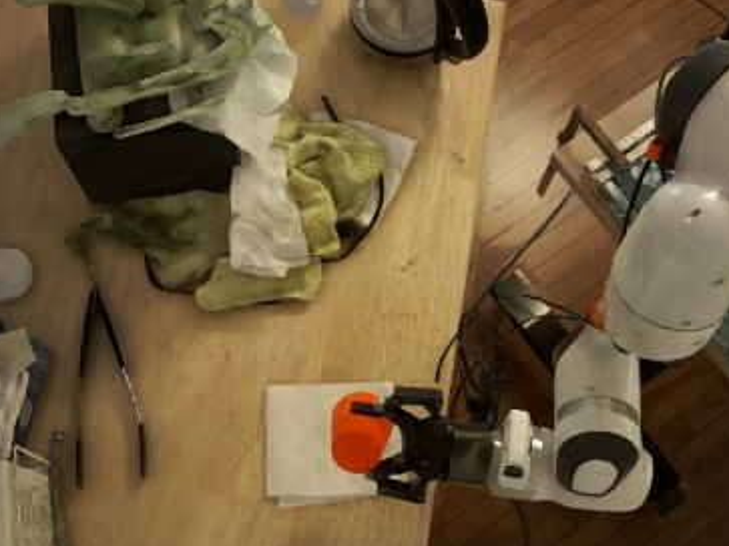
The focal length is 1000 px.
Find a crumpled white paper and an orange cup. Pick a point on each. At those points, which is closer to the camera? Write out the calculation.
Crumpled white paper: pixel (270, 215), depth ≈ 130.4 cm
Orange cup: pixel (352, 454), depth ≈ 114.0 cm
Depths: 114.0 < 130.4
Closer: orange cup
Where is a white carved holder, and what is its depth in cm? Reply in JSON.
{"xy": [27, 508], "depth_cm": 114.0}
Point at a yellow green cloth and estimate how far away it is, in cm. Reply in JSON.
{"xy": [328, 199], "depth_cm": 133.8}
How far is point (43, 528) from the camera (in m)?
1.206
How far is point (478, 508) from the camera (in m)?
2.205
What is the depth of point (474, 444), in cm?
115.0
